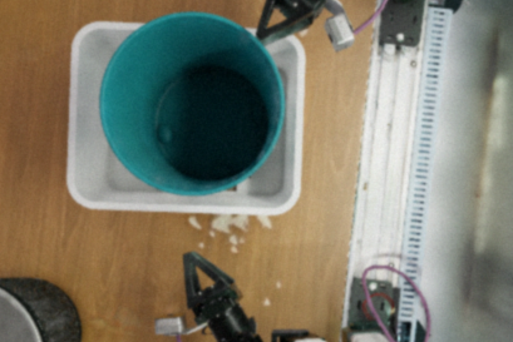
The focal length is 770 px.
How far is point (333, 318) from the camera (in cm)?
133.1
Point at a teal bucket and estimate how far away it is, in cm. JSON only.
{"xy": [166, 128], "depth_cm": 128.3}
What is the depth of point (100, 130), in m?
1.257
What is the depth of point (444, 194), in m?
1.342
